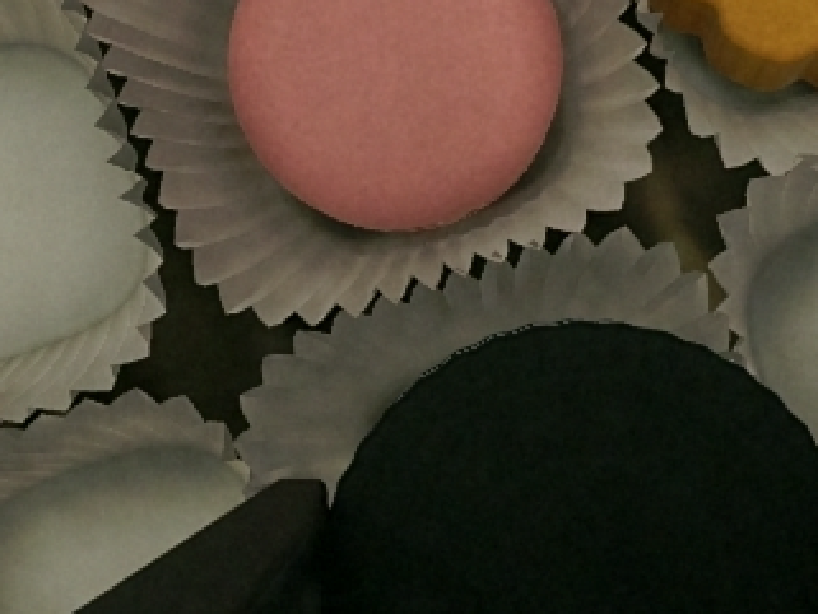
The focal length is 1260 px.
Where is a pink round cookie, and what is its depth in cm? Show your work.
Position in the image: (403, 77)
Endpoints: (229, 63), (562, 63)
Size in the image = 562 − 229 = 333 px
True size ≈ 4.0 cm
Depth = focal length × true size ÷ size in the image = 1260 × 4.0 ÷ 333 = 15.1 cm
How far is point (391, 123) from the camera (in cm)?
15.2
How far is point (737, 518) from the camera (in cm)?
10.4
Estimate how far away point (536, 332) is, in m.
0.105
